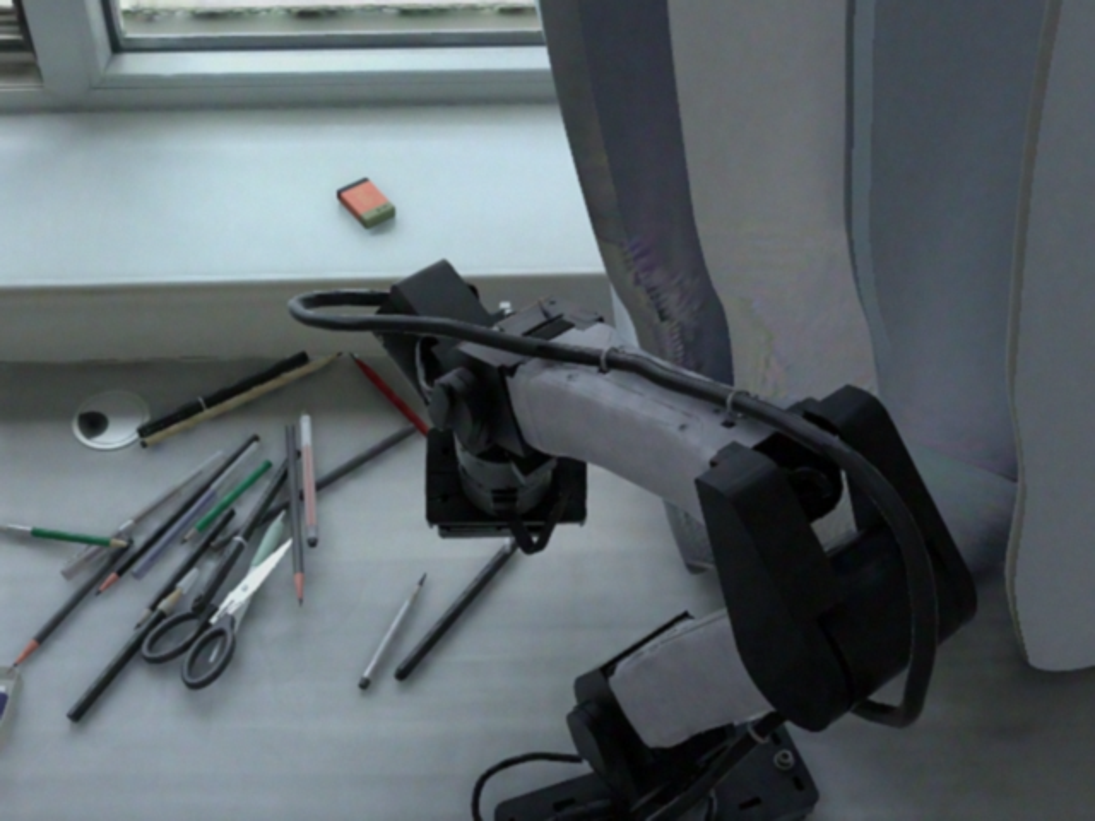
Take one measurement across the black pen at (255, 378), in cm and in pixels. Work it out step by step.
True span ≈ 9.0 cm
Edge pixels: (203, 403), (307, 355)
Span in pixels = √((307 - 203)² + (403 - 355)²) = 115 px
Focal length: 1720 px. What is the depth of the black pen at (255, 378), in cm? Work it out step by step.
Distance = focal length × true span / span in pixels = 1720 × 9.0 / 115 = 134.6 cm
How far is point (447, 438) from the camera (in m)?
1.08
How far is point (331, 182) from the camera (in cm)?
132.6
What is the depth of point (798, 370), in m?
1.11
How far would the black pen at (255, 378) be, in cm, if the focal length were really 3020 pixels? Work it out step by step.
Distance = focal length × true span / span in pixels = 3020 × 9.0 / 115 = 236.3 cm
